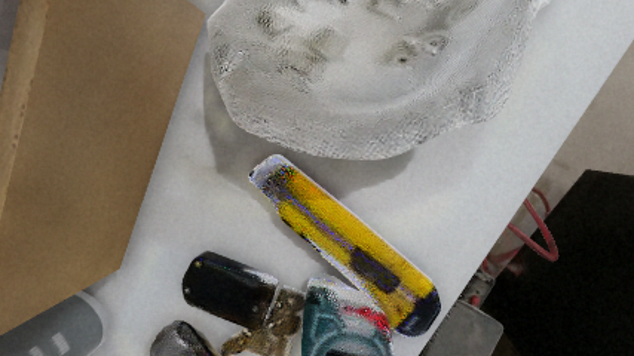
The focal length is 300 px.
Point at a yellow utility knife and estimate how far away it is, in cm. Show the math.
Position in the image: (317, 208)
Edges: (265, 159), (431, 324)
Size in the image = √((431 − 265)² + (324 − 159)²) = 234 px
Real size ≈ 14.5 cm
Distance = focal length × real size / size in the image = 300 × 14.5 / 234 = 18.6 cm
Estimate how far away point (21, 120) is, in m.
0.10
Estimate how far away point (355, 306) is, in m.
0.18
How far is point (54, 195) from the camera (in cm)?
12.7
